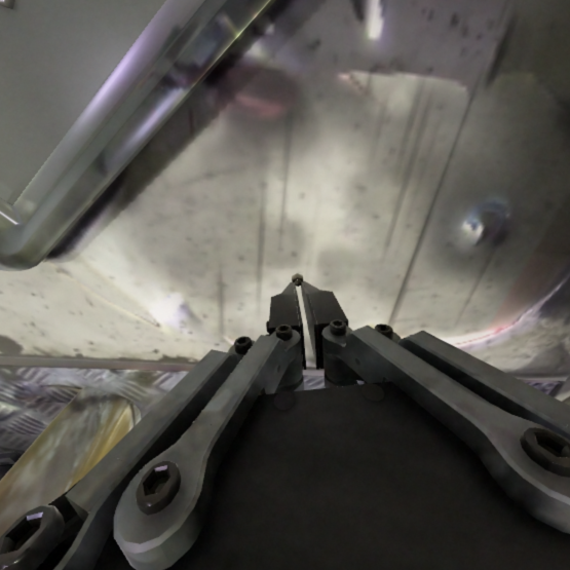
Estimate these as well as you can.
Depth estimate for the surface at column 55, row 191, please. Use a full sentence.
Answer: The picture puts the surface at column 55, row 191 at a depth of 6.0 inches.
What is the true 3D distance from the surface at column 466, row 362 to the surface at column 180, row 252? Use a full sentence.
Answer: The actual distance between the surface at column 466, row 362 and the surface at column 180, row 252 is close to 7.7 inches.
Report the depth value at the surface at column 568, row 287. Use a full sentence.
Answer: The z-distance from the camera to the surface at column 568, row 287 is 8.7 inches.
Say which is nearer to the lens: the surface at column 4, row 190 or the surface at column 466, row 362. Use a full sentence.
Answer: Checking the surface at column 4, row 190 against the surface at column 466, row 362, the one with less depth is the surface at column 466, row 362.
